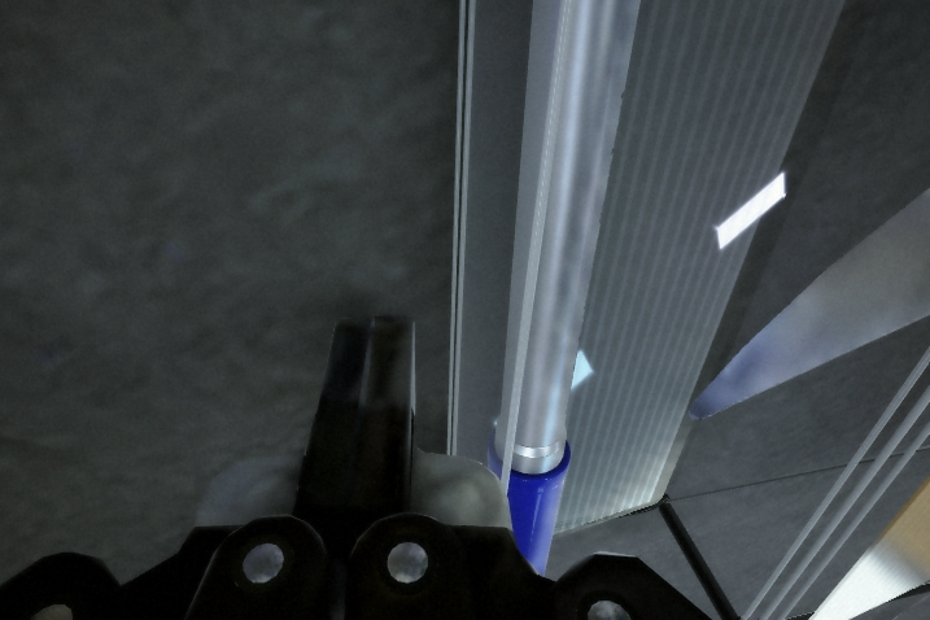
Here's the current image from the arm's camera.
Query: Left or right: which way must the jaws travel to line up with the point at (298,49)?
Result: Left.
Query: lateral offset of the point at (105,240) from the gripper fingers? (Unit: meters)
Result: Estimate: 0.046 meters left.
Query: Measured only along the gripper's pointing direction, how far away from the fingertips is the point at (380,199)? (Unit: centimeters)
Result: 1.9 centimeters from the fingertips.
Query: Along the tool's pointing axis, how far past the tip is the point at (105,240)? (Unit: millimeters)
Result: Looks like 8 millimeters.
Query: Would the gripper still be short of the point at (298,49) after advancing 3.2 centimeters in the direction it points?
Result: No
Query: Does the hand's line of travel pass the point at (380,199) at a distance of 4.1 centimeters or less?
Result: Yes
